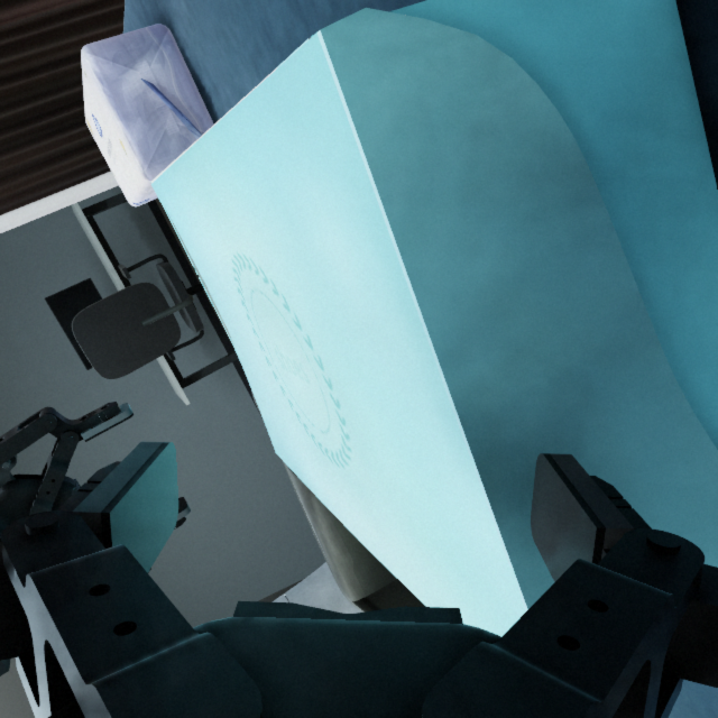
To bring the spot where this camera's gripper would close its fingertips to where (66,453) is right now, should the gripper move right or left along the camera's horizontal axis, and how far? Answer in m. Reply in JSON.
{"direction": "left", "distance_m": 0.208}

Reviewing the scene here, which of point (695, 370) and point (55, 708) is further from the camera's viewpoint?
point (695, 370)

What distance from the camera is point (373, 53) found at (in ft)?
0.392

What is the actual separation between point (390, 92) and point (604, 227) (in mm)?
65

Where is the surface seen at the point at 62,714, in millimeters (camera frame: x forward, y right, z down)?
(65, -32, 38)

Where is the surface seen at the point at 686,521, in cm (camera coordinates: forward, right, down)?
(17.4, 9.4, 4.7)

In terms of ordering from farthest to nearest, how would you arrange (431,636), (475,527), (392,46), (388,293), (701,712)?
(701,712) → (475,527) → (388,293) → (392,46) → (431,636)

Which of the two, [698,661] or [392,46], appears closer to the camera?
[698,661]

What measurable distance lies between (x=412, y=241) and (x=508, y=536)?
7.8 centimetres

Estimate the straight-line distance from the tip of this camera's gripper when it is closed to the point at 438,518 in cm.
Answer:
5.2

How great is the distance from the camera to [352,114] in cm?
12.2

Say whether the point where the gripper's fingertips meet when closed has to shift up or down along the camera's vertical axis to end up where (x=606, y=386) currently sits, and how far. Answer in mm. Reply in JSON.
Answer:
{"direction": "up", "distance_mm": 22}

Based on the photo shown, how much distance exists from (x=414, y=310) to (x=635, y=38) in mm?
93

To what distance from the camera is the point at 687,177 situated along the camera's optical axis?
167mm

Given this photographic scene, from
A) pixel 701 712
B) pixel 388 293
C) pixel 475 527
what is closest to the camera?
pixel 388 293

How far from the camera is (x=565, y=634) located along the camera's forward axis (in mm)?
69

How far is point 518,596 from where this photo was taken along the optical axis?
0.527 ft

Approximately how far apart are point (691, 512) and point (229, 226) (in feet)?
0.636

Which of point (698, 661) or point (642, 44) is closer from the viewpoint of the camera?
point (698, 661)

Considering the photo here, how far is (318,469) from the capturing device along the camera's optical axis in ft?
1.086

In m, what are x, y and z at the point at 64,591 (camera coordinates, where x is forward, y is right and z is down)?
(0.075, -0.036, 0.029)

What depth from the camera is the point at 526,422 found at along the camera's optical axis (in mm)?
149

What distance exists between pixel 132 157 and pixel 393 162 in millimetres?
469

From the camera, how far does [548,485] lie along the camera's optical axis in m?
0.133

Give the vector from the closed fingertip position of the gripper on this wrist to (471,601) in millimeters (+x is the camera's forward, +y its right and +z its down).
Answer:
(49, 38, 51)

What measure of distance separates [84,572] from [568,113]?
0.469ft

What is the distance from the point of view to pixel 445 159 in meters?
0.129
